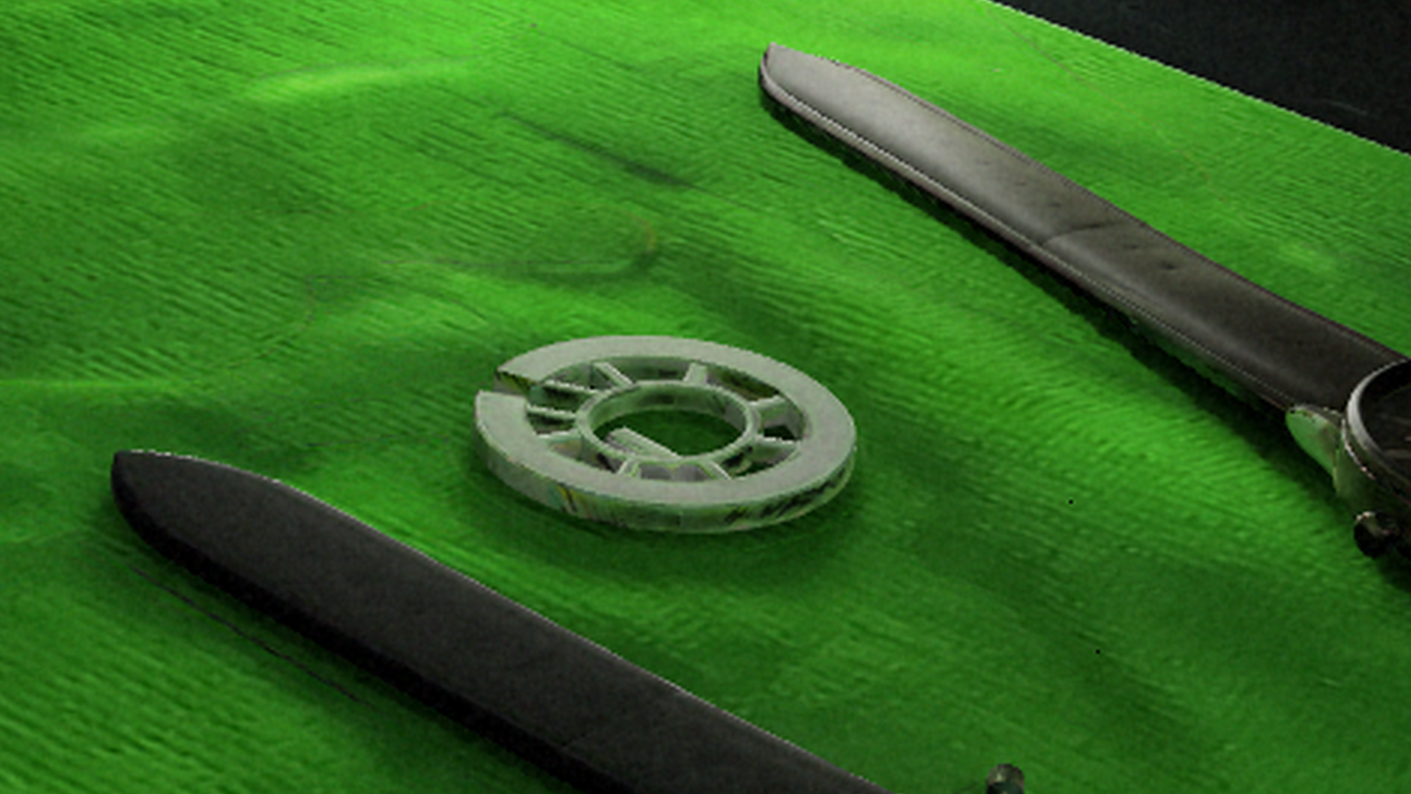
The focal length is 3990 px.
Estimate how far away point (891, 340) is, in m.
0.418
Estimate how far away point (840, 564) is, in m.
0.374
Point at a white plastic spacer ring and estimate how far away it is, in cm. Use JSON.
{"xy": [618, 477], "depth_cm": 37.7}
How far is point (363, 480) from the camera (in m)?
0.380
